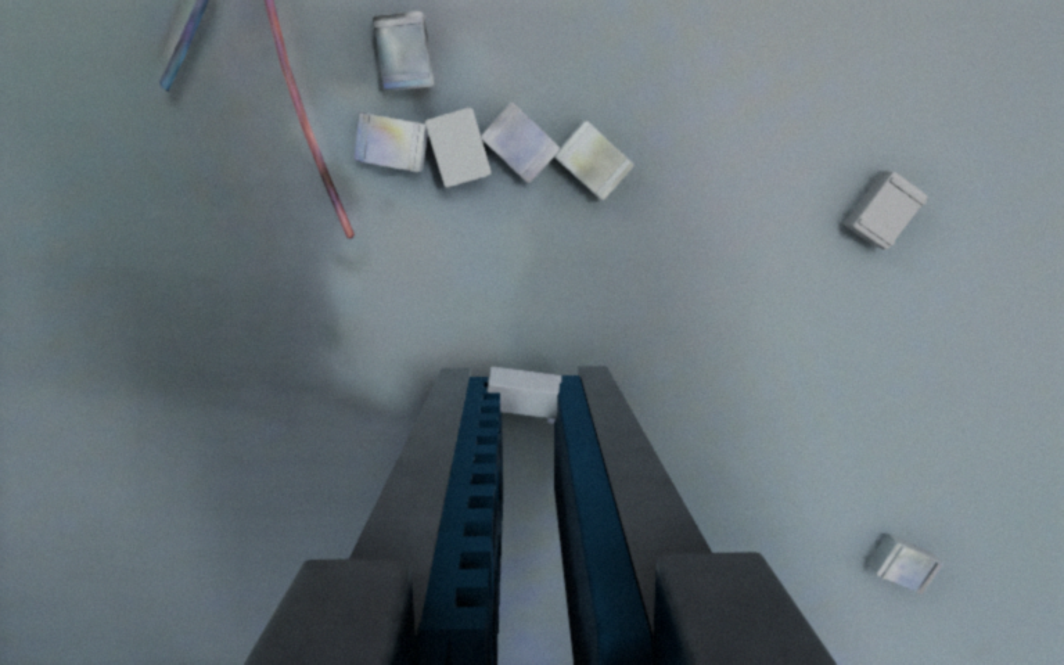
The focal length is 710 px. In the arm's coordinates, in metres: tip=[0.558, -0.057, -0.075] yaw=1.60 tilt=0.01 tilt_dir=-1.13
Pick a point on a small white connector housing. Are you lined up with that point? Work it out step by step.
Small white connector housing: pixel (885, 216)
Spot straight below the gripper: (524, 384)
Error right in the picture ~ 0.050 m
Error up in the picture ~ 0.025 m
Picture right, in the arm's axes = (cos(yaw), sin(yaw)) = (cos(1.60), sin(1.60)) = (-0.029, 1.000)
Picture up, in the arm's axes = (-sin(yaw), cos(yaw)) = (-1.000, -0.029)
Move = error right * picture right + error up * picture up = 0.050 * (-0.029, 1.000) + 0.025 * (-1.000, -0.029) = (-0.026, 0.049) m
New position = tip + move = (0.558, -0.057) + (-0.026, 0.049) = (0.532, -0.008) m
Length of the move = sqrt((-0.026)**2 + 0.049**2) = 0.055 m
Lined up (within 0.02 m)? 0.055 >= 0.02, so no
